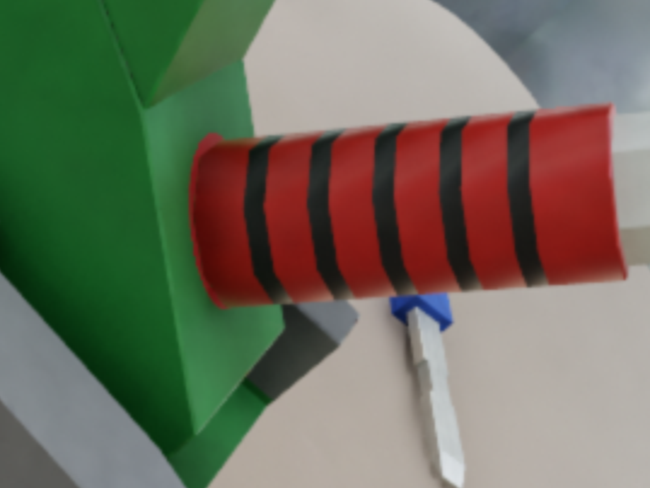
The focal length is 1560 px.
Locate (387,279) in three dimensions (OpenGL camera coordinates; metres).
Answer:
(0.006, -0.003, -0.142)

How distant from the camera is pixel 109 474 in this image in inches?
4.96

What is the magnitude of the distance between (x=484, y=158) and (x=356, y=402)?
0.26 meters

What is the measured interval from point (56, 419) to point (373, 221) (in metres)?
0.03

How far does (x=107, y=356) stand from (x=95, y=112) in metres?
0.02

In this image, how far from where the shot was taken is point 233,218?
5.57 inches

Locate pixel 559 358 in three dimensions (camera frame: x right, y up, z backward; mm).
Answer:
(81, -39, -540)

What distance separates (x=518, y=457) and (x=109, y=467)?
33.6cm

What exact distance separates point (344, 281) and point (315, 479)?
21.5 cm

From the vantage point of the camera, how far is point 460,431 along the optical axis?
43.3 centimetres

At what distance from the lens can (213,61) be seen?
0.484 ft

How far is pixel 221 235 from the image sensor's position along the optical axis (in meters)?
0.14

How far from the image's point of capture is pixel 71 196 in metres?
0.14

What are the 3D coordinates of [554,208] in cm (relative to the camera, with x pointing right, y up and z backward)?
(2.0, 0.3, -13.4)

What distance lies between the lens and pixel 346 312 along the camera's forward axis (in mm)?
183

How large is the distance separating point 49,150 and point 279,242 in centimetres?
2.2

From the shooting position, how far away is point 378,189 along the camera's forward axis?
0.453 feet

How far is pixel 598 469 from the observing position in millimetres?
496
